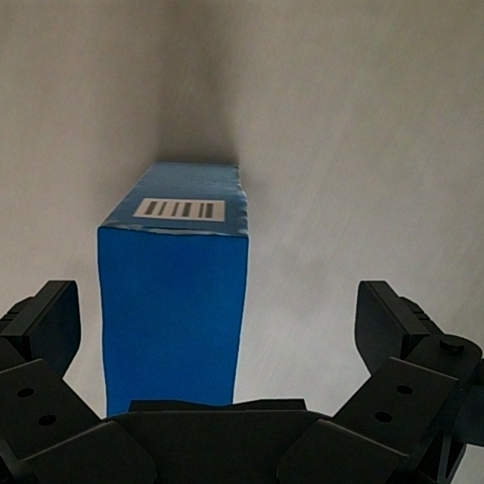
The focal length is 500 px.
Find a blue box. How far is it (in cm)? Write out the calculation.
Pixel: (177, 268)
Opposite edges: (100, 290), (246, 285)
Apparent size = √((246 - 100)² + (290 - 285)²) = 146 px
Actual size ≈ 4.9 cm
Distance from the camera = focal length · actual size / apparent size = 500 · 4.9 / 146 = 16.8 cm
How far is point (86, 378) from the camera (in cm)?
32.7
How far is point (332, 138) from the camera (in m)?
0.29
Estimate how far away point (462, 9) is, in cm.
27.6
